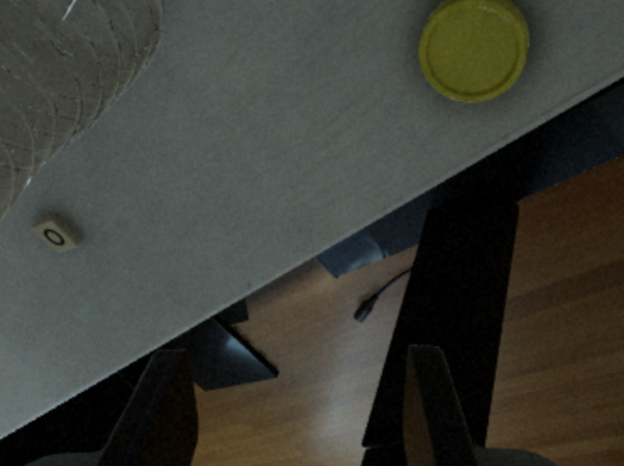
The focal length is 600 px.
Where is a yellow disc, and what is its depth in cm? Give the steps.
Location: (469, 56)
Opposite edges: (419, 46), (528, 46)
Size in pixels = 528 - 419 = 109 px
Actual size ≈ 3.2 cm
Depth = focal length * actual size / size in pixels = 600 * 3.2 / 109 = 17.6 cm
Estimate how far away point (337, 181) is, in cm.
24.0
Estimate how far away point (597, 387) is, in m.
1.298
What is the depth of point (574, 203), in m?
0.966
